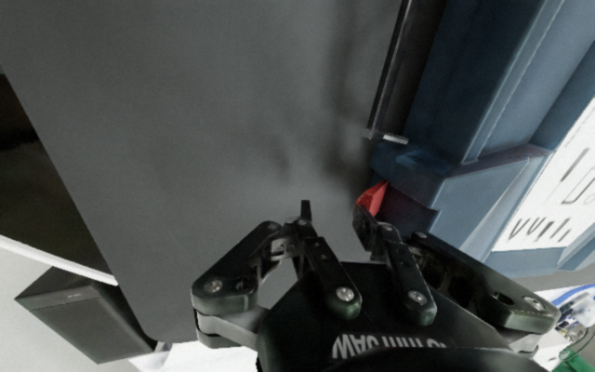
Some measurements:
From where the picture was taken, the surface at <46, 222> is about 47.7 cm away.
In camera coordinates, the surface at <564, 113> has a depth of 12.3 cm.
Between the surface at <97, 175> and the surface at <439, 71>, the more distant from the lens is the surface at <97, 175>.
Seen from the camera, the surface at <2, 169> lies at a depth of 46.5 cm.
